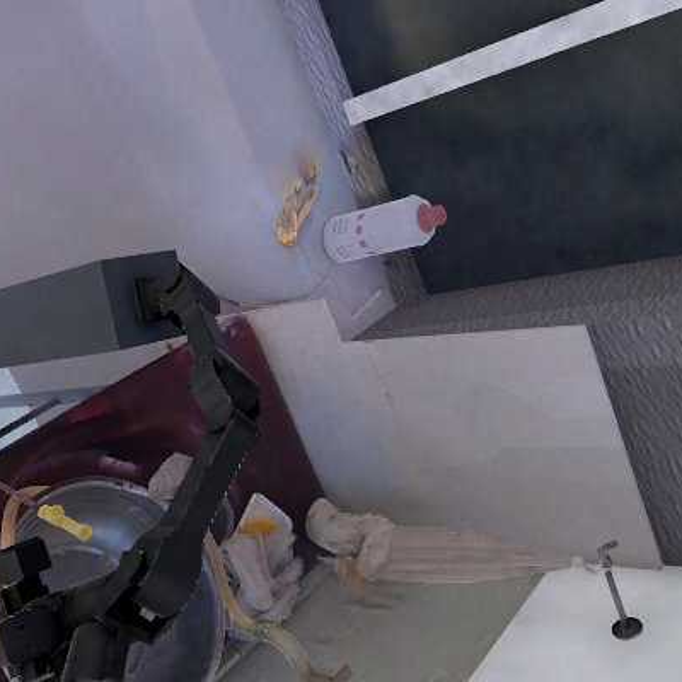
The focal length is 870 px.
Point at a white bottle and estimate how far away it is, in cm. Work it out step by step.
Position in the image: (393, 227)
Edge pixels: (371, 207), (383, 253)
Apparent size = sqrt((383 - 371)**2 + (253 - 207)**2) = 48 px
Real size ~ 7.5 cm
Distance from the camera = focal length * real size / apparent size = 870 * 7.5 / 48 = 135.9 cm
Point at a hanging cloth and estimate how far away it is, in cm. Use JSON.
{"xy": [408, 560], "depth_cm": 127.4}
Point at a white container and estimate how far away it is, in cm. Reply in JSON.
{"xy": [265, 507], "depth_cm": 149.2}
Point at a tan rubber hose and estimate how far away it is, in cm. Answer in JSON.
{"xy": [220, 573], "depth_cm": 127.6}
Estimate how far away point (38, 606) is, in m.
0.930
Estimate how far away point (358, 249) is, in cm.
140.9
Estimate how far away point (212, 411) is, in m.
0.997
